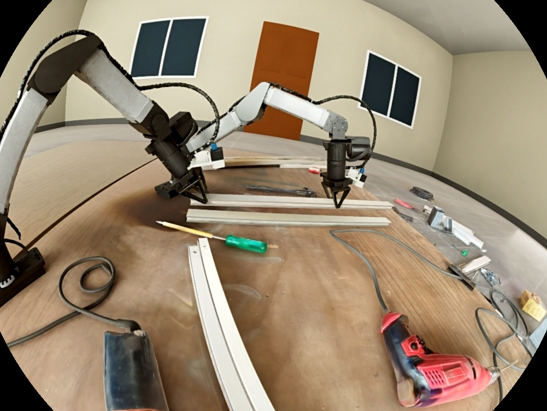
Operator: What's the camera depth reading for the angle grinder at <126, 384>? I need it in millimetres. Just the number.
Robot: 105
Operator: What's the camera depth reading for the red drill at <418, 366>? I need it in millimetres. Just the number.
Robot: 168
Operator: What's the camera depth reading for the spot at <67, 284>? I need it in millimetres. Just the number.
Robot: 221
